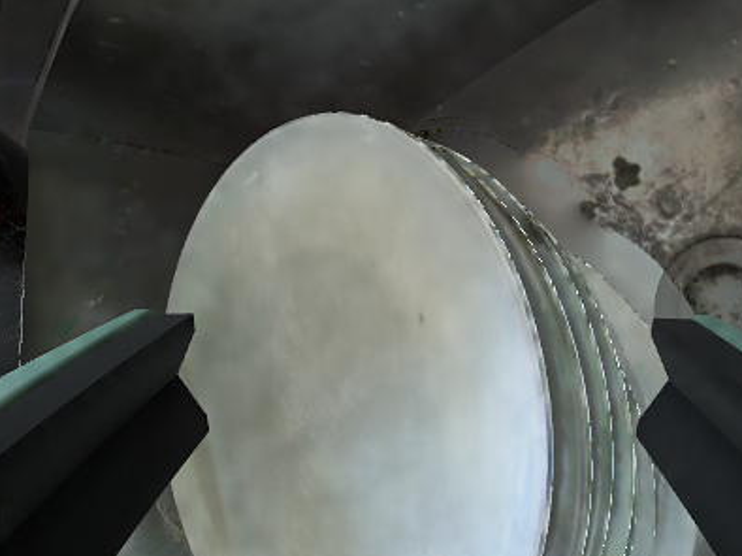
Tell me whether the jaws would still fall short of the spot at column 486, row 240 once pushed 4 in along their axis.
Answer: No.
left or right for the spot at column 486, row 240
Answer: right
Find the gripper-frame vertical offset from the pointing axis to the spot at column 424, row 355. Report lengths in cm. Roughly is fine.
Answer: 3 down
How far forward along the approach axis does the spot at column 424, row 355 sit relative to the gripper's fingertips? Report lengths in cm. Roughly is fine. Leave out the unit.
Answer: 9
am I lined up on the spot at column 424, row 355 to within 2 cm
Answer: No.
